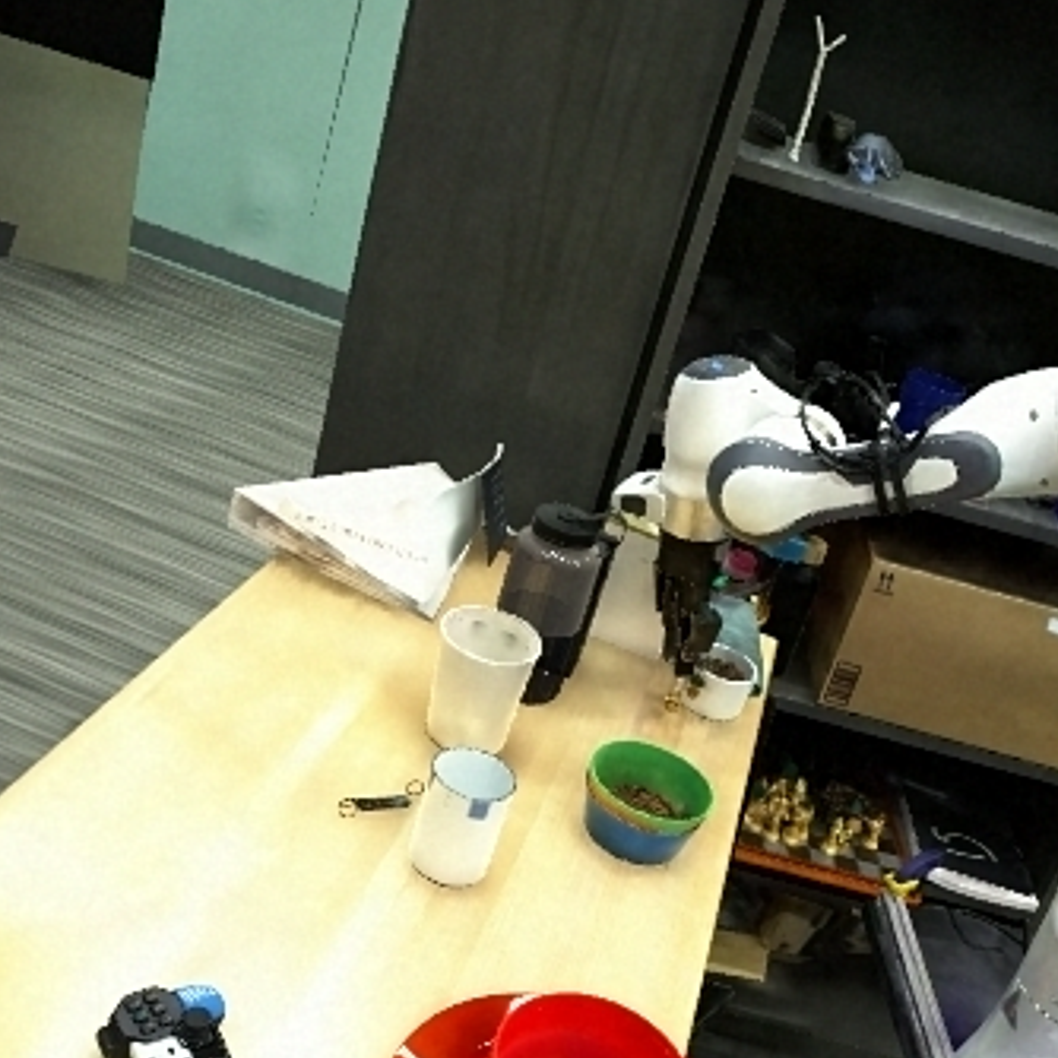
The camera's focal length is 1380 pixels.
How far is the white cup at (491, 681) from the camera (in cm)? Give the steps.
Real span: about 8.8 cm
Edge pixels: (434, 673), (525, 687)
Apparent span = sqrt((525 - 434)^2 + (687 - 673)^2) = 92 px
Depth = focal length * real span / apparent span = 1380 * 8.8 / 92 = 132.0 cm
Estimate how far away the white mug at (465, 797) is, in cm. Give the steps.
Real span: about 11.8 cm
Edge pixels: (434, 883), (482, 751)
Apparent span = sqrt((482 - 434)^2 + (883 - 751)^2) = 140 px
Depth = focal length * real span / apparent span = 1380 * 11.8 / 140 = 116.3 cm
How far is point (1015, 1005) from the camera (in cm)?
135.6
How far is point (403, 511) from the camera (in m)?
1.547
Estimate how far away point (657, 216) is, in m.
1.892
